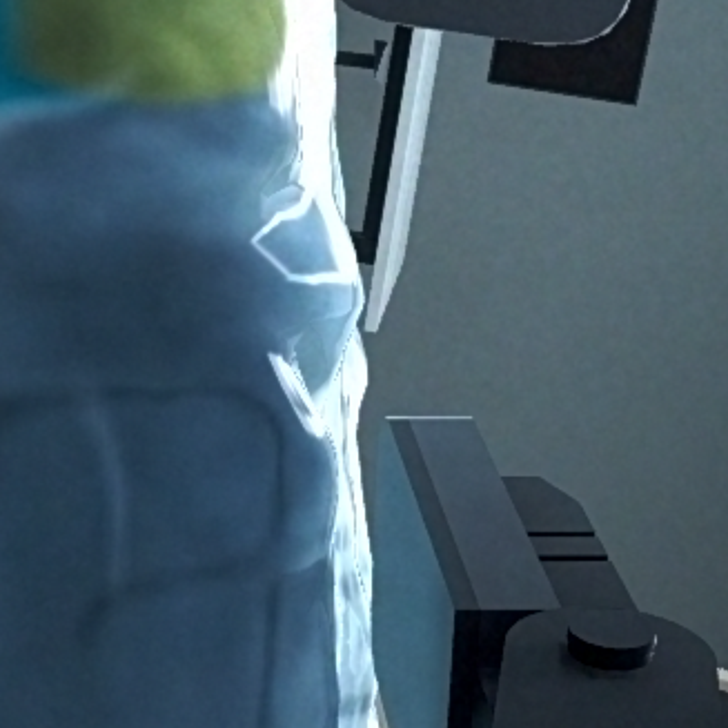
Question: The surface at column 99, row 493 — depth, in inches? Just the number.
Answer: 4.9

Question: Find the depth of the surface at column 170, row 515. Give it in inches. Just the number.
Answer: 4.9

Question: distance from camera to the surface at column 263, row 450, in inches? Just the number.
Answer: 5.0

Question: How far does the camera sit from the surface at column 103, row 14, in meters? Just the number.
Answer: 0.117

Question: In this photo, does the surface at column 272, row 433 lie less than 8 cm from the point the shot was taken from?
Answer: No.

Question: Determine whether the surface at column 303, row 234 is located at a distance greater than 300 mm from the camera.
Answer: No.

